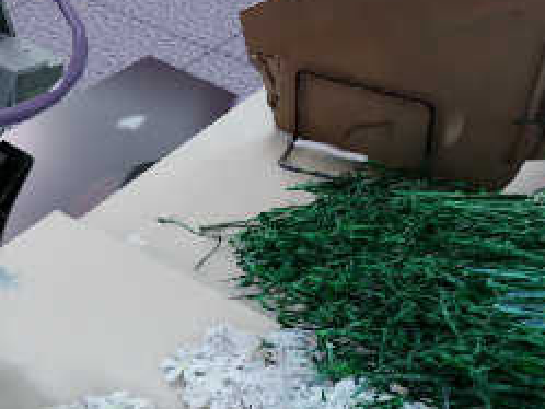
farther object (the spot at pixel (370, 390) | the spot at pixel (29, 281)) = spot at pixel (29, 281)
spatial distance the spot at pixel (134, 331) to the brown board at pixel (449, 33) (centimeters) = 34.2
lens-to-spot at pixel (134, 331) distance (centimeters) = 58.4
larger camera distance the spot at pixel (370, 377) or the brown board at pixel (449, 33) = brown board at pixel (449, 33)
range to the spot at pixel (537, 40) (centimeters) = 60.0
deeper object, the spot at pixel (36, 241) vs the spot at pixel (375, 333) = spot at pixel (36, 241)
